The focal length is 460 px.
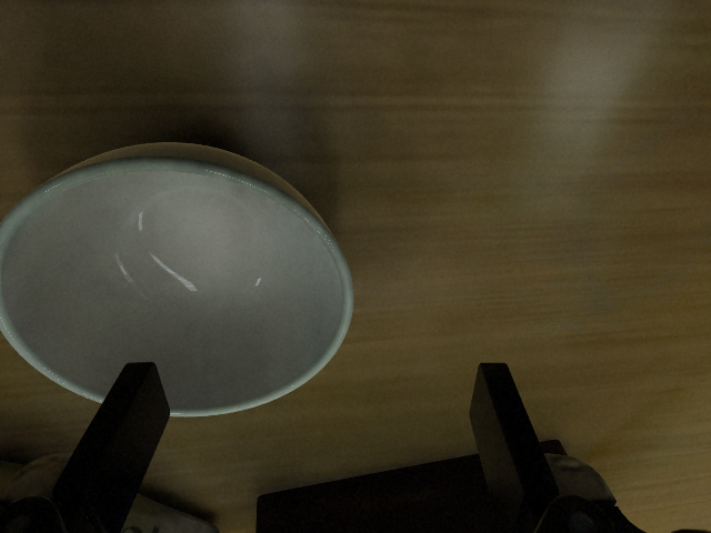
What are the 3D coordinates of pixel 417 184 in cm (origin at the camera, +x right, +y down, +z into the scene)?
(3.1, -4.0, 22.6)

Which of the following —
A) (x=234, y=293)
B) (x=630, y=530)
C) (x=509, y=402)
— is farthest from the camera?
(x=234, y=293)

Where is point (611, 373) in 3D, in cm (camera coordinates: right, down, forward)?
(20.3, 8.5, 36.1)

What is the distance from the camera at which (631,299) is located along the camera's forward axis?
0.31m

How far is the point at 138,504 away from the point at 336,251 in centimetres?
29.6

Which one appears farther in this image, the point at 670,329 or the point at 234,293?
the point at 670,329

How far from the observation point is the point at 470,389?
34.4 centimetres

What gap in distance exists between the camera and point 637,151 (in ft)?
0.77

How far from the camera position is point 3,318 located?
161mm

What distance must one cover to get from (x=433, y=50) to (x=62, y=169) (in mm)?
164

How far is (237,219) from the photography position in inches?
8.44

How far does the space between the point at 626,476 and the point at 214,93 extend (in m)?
0.55

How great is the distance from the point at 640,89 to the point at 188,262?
0.756ft

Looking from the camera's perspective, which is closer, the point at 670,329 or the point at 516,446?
the point at 516,446

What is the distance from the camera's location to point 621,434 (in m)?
0.43

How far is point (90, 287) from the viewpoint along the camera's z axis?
204mm

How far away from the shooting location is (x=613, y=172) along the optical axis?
240mm
